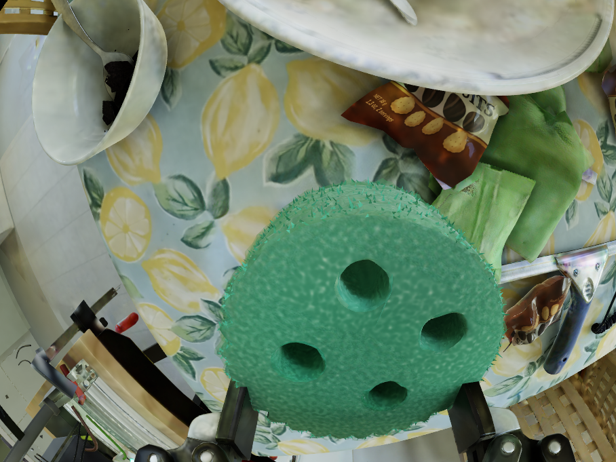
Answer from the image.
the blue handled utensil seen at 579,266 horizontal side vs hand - Right
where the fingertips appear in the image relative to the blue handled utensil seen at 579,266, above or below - Below
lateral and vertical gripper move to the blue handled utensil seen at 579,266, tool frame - Right: 24.3 cm, then down: 3.8 cm
